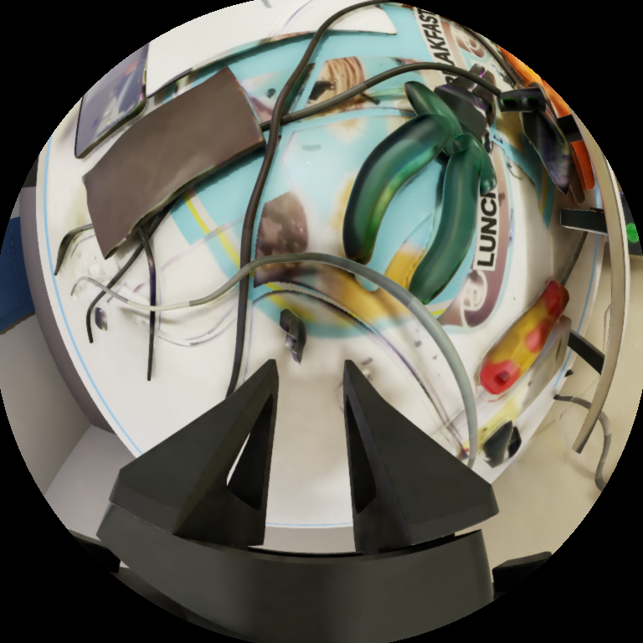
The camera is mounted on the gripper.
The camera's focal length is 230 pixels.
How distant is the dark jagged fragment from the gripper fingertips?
Roughly 26 millimetres.
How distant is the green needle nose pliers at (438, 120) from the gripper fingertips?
Roughly 131 millimetres.
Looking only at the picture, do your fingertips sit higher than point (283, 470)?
Yes.
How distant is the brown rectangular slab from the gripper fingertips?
Roughly 134 millimetres.
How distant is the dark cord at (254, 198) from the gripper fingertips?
Roughly 85 millimetres.
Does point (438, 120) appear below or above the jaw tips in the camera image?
Above.
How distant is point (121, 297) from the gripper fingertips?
Roughly 112 millimetres.
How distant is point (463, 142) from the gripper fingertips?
Roughly 133 millimetres.
